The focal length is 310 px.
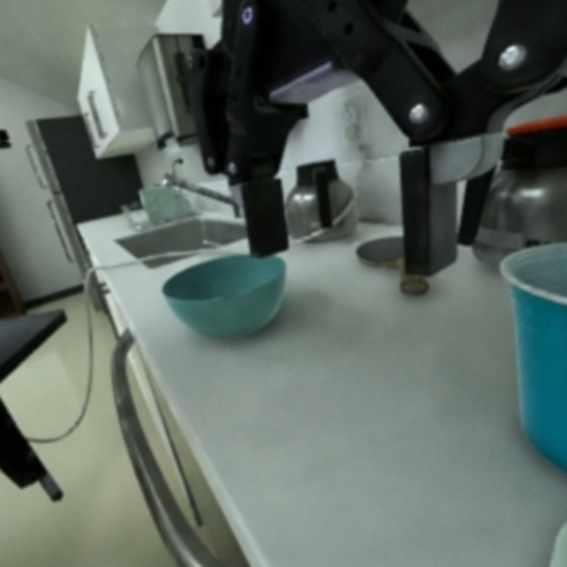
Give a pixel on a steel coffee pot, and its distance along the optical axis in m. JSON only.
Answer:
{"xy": [321, 198], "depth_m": 0.631}

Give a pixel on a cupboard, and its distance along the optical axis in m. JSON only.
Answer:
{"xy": [109, 102], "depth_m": 1.319}

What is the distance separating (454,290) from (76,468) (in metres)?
1.568

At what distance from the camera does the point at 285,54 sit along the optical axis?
10.3 centimetres

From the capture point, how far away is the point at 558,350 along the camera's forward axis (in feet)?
0.598

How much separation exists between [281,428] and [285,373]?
0.216ft

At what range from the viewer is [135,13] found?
51.49 inches

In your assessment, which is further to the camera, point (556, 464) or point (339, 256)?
point (339, 256)

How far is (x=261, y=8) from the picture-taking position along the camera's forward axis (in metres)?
0.098

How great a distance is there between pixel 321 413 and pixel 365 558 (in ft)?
0.316

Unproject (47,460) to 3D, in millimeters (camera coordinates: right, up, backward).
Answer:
(-1078, -770, -1288)

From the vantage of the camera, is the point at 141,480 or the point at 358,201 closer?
the point at 141,480

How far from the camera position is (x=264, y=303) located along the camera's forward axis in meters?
0.369

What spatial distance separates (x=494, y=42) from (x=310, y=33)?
0.179 feet

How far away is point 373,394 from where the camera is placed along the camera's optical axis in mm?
283

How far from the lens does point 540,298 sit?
0.177 metres

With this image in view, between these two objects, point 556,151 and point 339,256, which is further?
point 339,256

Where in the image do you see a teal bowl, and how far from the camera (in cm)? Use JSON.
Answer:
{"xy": [225, 308], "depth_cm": 34.5}

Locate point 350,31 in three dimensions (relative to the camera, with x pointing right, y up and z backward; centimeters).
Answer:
(1.6, 7.0, -8.2)

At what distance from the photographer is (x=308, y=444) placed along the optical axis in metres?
0.243
